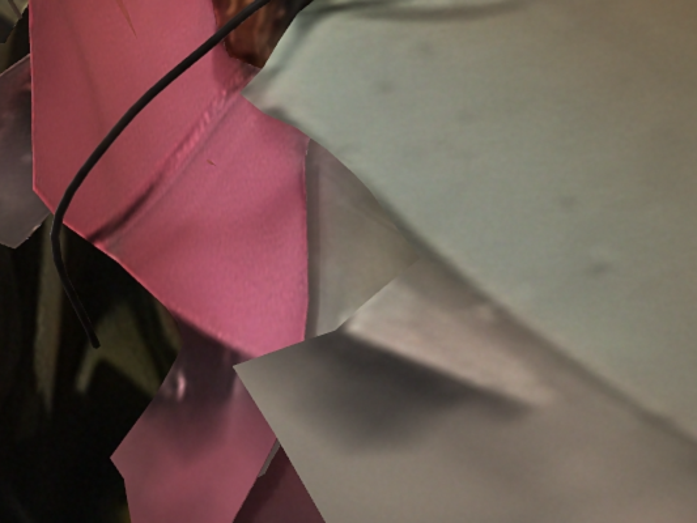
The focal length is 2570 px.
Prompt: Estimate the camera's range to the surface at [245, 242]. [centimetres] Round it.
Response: 110 cm

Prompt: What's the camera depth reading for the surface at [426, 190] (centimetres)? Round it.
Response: 103 cm

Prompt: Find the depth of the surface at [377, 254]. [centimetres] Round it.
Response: 105 cm

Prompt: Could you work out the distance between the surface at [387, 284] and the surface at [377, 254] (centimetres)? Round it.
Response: 5 cm

